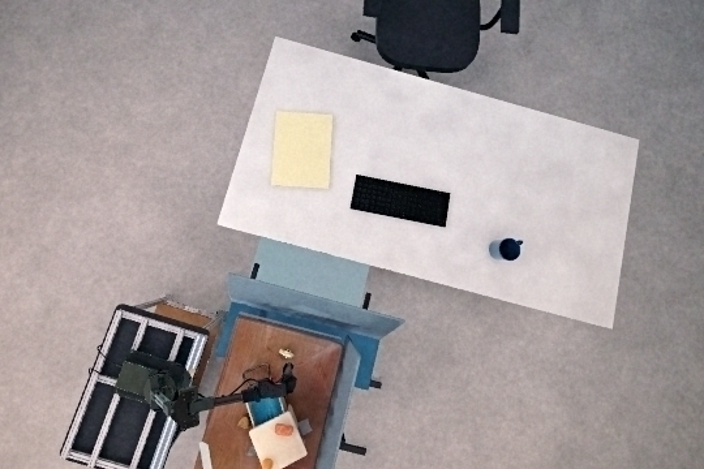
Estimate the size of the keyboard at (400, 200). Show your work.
Real size ≈ 35.8 cm
Edge pixels: (353, 191), (448, 210)
Size in pixels = √((448 - 353)² + (210 - 191)²) = 97 px
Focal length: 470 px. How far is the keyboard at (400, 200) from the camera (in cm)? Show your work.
Distance from the camera = focal length × real size / size in pixels = 470 × 35.8 / 97 = 173.5 cm
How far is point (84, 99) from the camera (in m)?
2.41
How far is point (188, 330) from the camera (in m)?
1.67
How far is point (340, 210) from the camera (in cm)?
170.6
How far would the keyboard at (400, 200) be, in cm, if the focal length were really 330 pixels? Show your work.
Distance from the camera = focal length × real size / size in pixels = 330 × 35.8 / 97 = 121.8 cm
